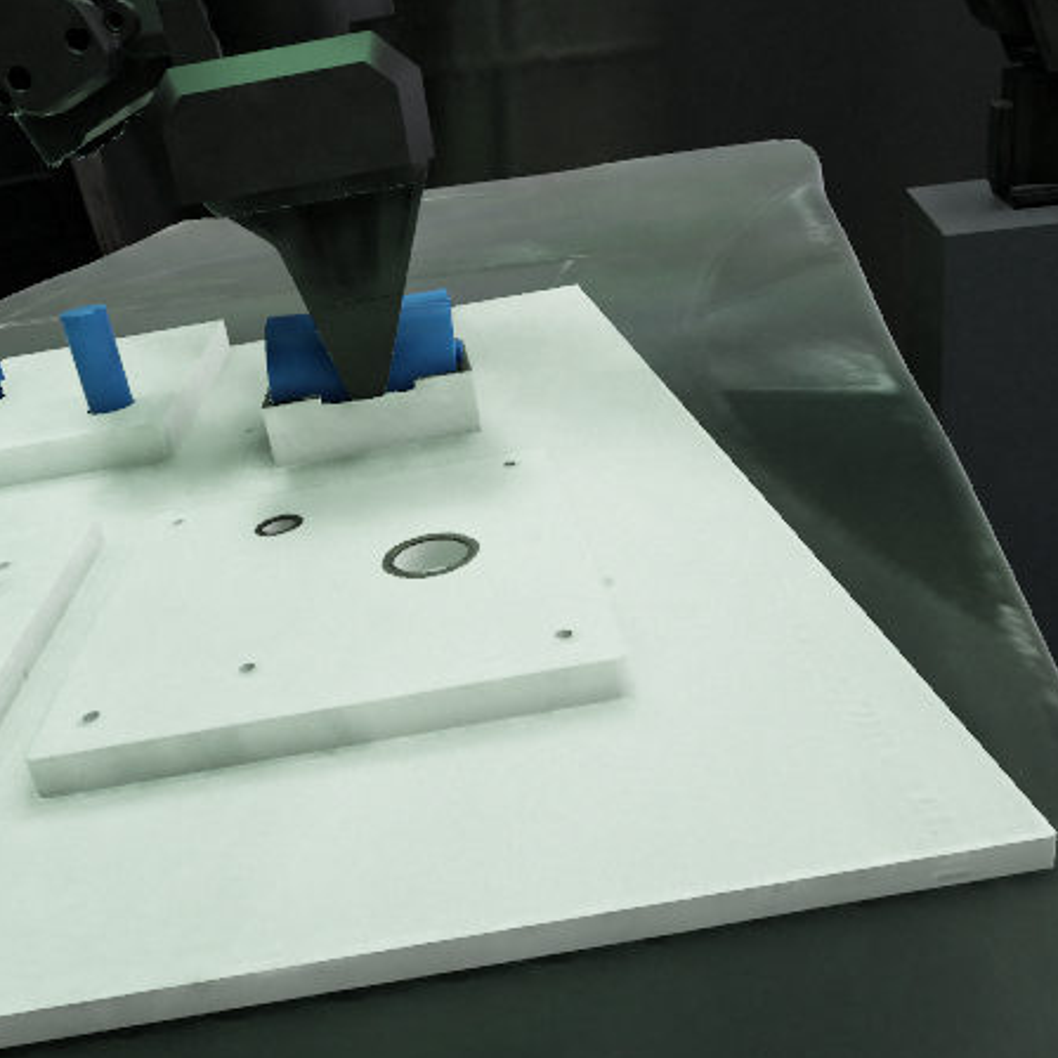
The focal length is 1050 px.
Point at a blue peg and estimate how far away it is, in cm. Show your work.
Location: (95, 364)
Opposite edges: (81, 307), (113, 413)
Apparent size = √((113 − 81)² + (413 − 307)²) = 111 px
Actual size ≈ 3.8 cm
Distance from the camera = focal length × actual size / apparent size = 1050 × 3.8 / 111 = 35.9 cm
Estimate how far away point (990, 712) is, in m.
0.178
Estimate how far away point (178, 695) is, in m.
0.198
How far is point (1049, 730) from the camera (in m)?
0.171
